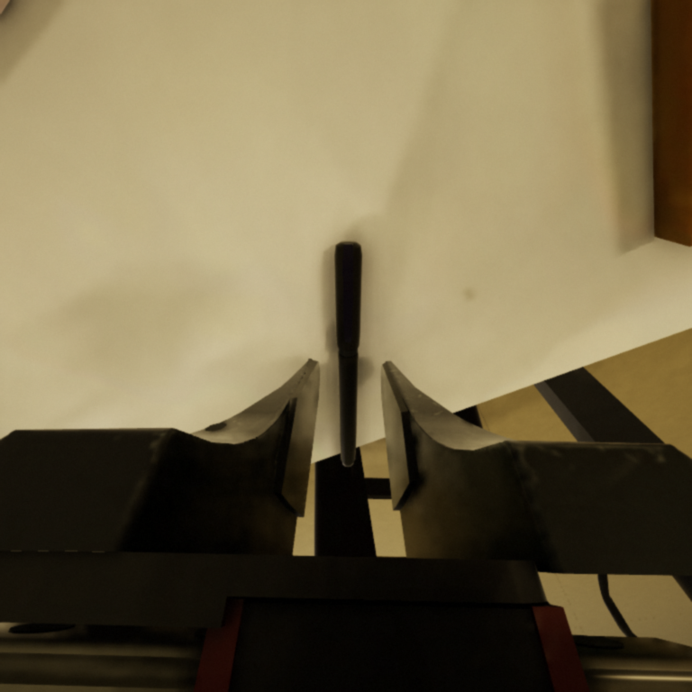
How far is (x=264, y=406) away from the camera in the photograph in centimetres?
9.1

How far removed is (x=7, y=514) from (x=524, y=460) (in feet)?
0.174

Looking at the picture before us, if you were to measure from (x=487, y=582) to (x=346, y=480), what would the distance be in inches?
18.33

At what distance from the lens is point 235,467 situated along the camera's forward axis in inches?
2.10

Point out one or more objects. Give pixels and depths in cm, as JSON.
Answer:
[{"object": "black cylinder", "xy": [344, 333], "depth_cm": 13.2}, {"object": "black pen", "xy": [346, 429], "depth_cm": 17.4}]

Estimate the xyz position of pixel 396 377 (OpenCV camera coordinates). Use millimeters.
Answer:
(20, 13, 117)

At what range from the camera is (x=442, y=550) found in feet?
0.201

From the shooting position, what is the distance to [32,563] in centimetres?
2.7

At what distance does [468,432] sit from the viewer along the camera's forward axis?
0.229ft

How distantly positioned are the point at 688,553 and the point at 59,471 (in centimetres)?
6.2

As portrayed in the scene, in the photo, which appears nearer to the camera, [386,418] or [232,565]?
[232,565]

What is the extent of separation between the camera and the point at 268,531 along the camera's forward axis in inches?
3.01

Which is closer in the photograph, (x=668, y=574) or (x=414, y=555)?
(x=668, y=574)

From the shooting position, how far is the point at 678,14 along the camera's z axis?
0.264ft

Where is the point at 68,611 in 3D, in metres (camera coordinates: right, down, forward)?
(-0.024, 0.023, 0.025)

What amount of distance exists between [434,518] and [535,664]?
0.145 ft

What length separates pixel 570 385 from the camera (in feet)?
1.049

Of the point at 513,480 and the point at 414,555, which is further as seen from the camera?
the point at 414,555
